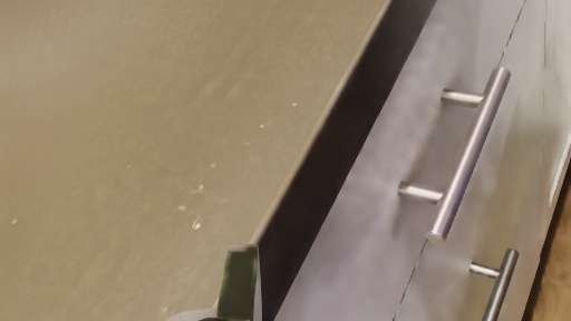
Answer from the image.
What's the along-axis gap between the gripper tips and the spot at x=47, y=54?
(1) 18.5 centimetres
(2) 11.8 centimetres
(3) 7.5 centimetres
1
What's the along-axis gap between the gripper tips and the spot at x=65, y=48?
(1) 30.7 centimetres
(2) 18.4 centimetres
2
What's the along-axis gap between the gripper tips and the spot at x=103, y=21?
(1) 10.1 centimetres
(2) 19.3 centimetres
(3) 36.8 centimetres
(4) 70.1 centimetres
2
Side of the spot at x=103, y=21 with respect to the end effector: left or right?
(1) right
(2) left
2
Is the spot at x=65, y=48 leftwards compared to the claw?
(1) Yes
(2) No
1
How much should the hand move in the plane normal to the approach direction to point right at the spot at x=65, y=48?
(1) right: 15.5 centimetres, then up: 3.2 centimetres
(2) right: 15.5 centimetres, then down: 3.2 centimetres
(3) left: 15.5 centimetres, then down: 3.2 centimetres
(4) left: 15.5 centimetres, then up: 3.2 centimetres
4
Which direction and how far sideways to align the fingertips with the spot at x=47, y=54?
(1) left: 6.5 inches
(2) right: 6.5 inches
1
